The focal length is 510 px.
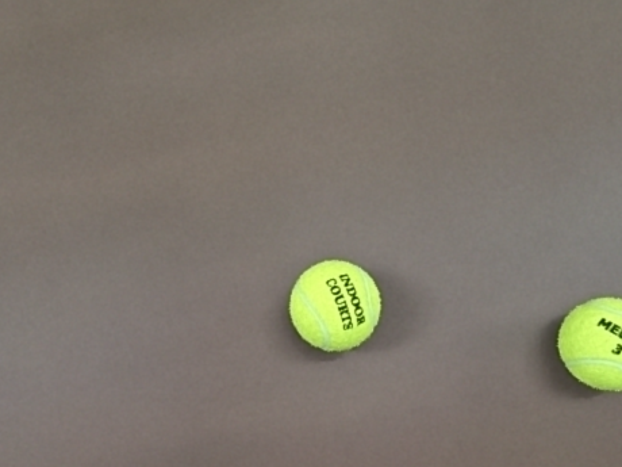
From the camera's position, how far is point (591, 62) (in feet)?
1.558

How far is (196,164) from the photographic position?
1.514 ft

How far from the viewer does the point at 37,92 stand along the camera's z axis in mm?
487

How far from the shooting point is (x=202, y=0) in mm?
507

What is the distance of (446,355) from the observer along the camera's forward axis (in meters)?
0.407

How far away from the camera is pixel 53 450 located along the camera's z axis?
15.66 inches

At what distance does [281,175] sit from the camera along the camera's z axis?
0.456m

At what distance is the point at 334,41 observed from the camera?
1.608 ft

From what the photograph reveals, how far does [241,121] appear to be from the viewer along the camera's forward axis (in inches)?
18.56
